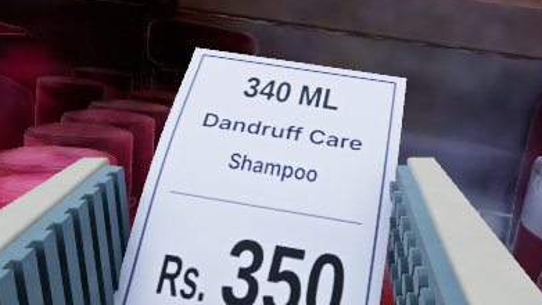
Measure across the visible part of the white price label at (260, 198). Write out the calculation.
True span ~ 4.0 cm
Opposite edges: (145, 181), (389, 218)
Span in pixels = sqrt((389 - 145)**2 + (218 - 181)**2) = 247 px
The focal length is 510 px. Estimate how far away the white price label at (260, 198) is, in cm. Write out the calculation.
Distance from the camera = focal length * true span / span in pixels = 510 * 4.0 / 247 = 8.3 cm
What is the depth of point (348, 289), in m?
0.078
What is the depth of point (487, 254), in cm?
5.3
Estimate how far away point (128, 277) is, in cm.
7.9
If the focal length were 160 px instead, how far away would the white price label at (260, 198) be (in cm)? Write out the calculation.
Distance from the camera = focal length * true span / span in pixels = 160 * 4.0 / 247 = 2.6 cm
